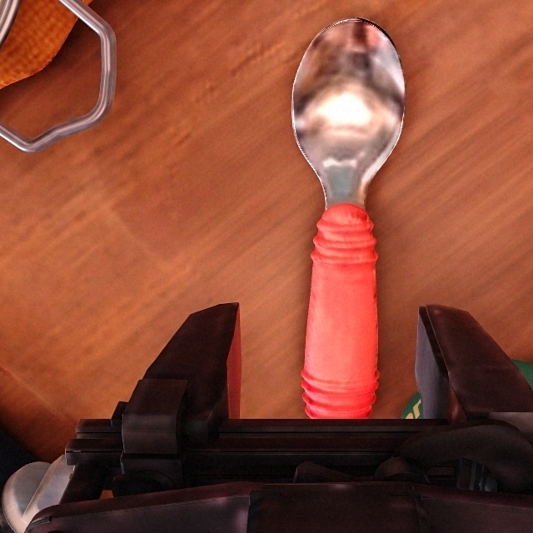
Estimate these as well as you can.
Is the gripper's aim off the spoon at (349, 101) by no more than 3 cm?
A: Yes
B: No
B: No
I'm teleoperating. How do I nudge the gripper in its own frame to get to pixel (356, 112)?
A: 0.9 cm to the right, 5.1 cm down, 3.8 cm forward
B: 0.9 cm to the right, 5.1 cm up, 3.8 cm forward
B: 0.9 cm to the right, 5.1 cm up, 3.8 cm forward
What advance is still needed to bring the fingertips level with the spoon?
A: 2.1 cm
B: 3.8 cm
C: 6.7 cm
B: 3.8 cm
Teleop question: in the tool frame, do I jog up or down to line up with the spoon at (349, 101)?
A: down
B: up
B: up
